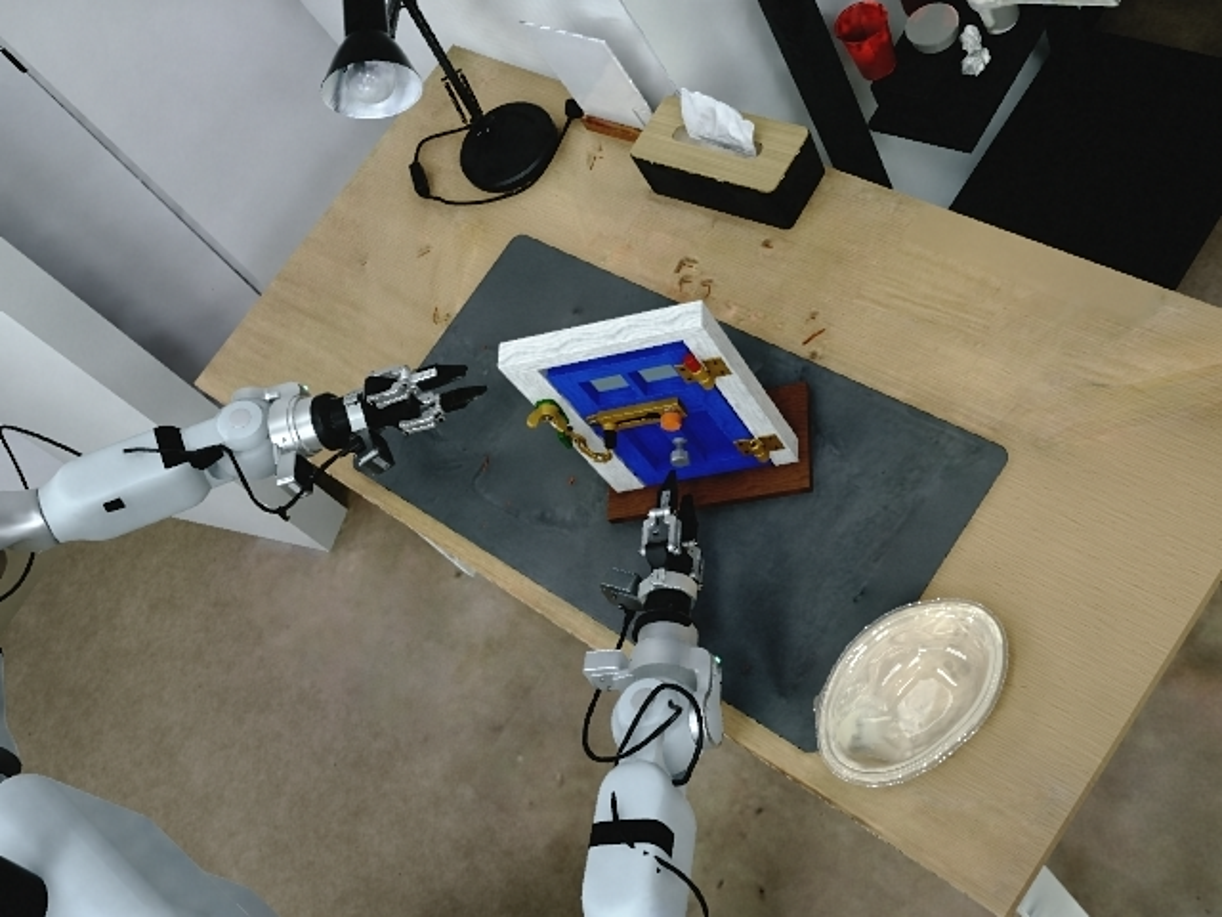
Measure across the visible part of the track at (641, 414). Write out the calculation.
Actual span ≈ 9.9 cm
Edge pixels: (599, 422), (685, 406)
Span in the image = √((685 - 599)² + (422 - 406)²) = 87 px
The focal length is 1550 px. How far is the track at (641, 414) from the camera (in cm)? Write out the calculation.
Distance from the camera = focal length · actual span / span in the image = 1550 · 9.9 / 87 = 176.4 cm
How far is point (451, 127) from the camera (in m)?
2.319
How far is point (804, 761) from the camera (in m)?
1.646
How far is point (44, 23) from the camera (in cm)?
232.0
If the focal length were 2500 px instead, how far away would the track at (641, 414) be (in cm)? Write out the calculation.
Distance from the camera = focal length · actual span / span in the image = 2500 · 9.9 / 87 = 284.5 cm
